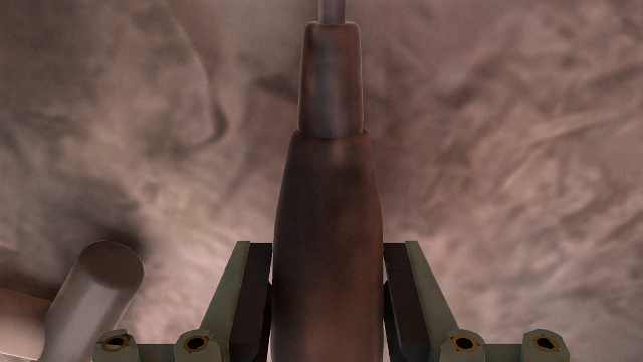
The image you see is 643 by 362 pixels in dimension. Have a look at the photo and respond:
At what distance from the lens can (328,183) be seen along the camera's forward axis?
15.8cm

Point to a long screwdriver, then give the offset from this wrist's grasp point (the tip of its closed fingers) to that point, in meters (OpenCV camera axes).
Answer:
[329,315], offset (0.000, 0.010, -0.026)

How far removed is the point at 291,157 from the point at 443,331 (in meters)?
0.063

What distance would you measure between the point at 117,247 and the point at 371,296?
0.112m

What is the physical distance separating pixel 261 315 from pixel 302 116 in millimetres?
56

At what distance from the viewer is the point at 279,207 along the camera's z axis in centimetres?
17.1

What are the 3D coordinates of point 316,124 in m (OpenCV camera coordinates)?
(-0.001, -0.016, 0.157)

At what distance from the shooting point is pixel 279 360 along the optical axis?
0.600ft

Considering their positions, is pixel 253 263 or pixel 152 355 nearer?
pixel 152 355

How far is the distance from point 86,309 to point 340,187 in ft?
0.396

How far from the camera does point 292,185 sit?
0.536 feet

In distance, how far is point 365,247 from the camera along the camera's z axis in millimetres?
166

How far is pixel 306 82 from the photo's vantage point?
0.156 meters

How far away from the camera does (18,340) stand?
22.6 cm

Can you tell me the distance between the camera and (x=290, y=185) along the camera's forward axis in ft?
0.538

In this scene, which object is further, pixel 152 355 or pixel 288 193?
pixel 288 193

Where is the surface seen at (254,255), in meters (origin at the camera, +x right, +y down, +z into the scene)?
(-0.022, 0.024, 0.183)
